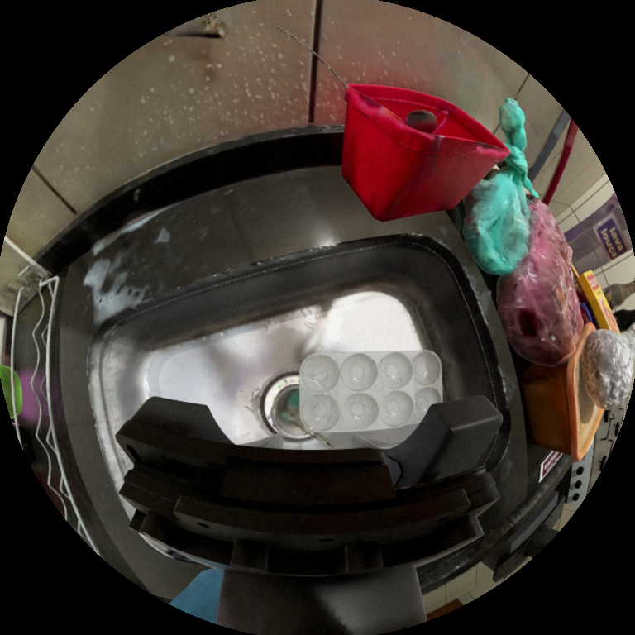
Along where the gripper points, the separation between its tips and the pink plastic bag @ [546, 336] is 9mm.
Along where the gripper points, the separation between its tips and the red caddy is 64mm.
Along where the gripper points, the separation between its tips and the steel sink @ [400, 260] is 192mm.
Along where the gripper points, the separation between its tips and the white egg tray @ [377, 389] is 114mm.
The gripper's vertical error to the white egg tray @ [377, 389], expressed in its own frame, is 49mm down.
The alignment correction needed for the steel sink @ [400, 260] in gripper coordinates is 120mm right and 105mm up.
